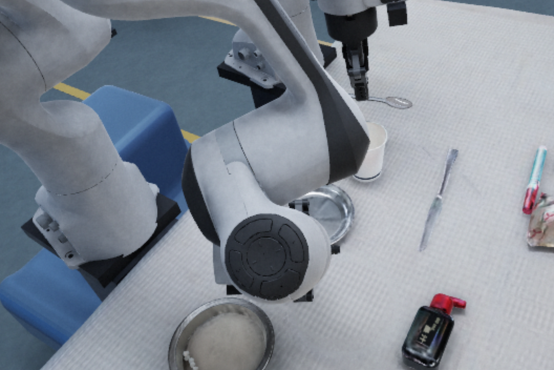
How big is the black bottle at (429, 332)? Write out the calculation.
Physical size ~ 8.1 cm
Edges: (415, 369), (439, 309)
Size in pixels = sqrt((439 - 415)**2 + (369 - 309)**2) = 65 px
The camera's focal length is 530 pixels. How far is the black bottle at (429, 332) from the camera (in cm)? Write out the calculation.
Distance from the camera = focal length * physical size / size in pixels = 530 * 8.1 / 65 = 66.0 cm
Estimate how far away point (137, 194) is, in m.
0.826
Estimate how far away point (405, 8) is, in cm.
71.3
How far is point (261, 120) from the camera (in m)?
0.484
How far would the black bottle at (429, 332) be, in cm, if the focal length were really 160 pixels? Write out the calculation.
Distance from the camera = focal length * physical size / size in pixels = 160 * 8.1 / 65 = 19.9 cm
